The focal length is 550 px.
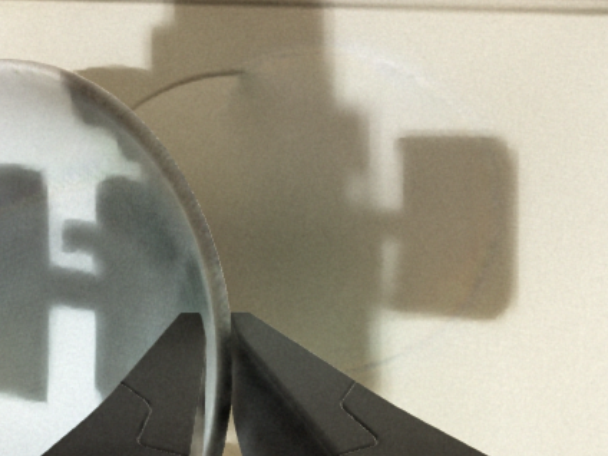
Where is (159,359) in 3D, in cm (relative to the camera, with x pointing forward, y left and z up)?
(7.8, 2.1, -1.9)

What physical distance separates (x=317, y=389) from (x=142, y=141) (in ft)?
0.195

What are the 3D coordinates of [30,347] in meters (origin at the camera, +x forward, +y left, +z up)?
(0.145, 0.079, -0.035)

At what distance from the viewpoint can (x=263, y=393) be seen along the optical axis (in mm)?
79

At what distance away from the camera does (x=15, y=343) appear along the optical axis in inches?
5.73

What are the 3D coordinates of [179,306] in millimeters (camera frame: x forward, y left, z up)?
(129, 30, -19)

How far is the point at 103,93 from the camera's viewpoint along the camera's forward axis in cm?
10.7

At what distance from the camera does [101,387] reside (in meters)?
0.140

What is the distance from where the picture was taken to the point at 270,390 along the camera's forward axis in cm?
7.6

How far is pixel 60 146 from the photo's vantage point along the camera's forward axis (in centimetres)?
13.2

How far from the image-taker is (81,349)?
0.142 metres

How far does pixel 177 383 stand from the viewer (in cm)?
7.0

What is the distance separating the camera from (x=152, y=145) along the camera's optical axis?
10.4cm

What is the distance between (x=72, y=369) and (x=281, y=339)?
0.269ft
